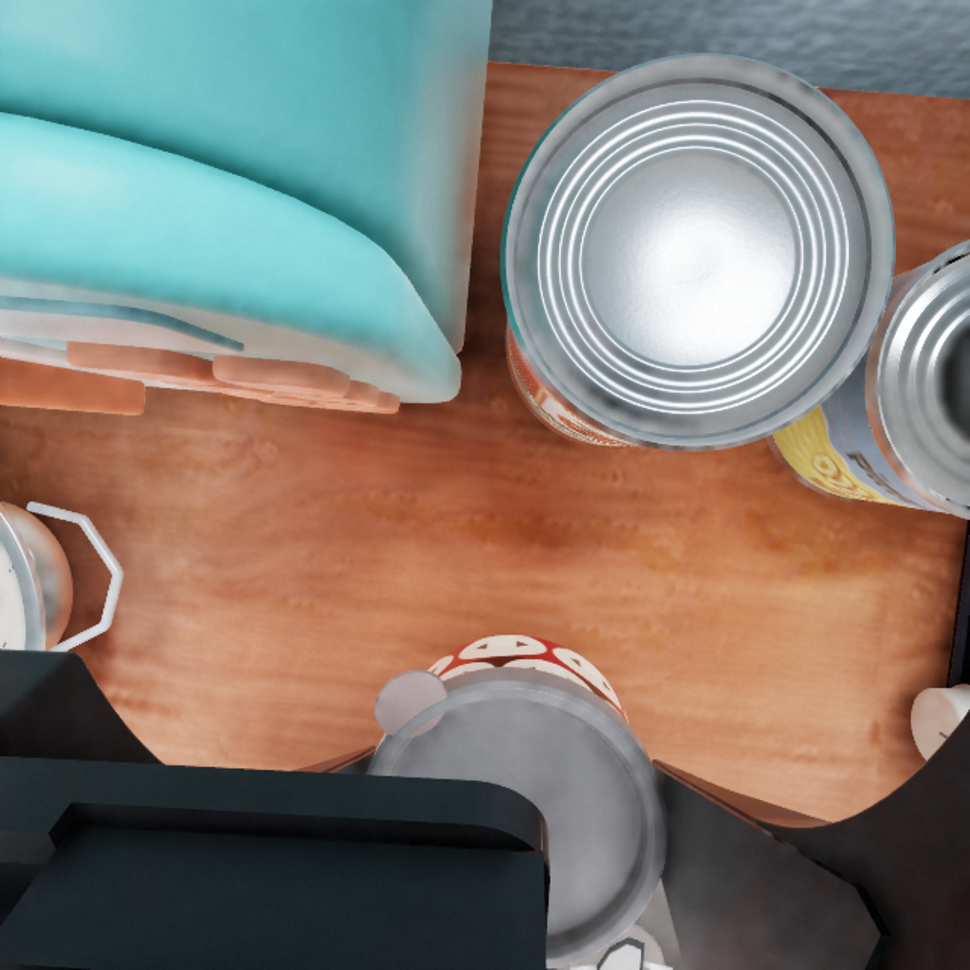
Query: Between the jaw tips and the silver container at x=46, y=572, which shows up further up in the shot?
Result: the silver container at x=46, y=572
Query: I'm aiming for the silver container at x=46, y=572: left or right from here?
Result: left
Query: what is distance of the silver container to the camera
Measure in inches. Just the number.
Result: 8
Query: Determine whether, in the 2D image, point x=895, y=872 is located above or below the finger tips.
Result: below
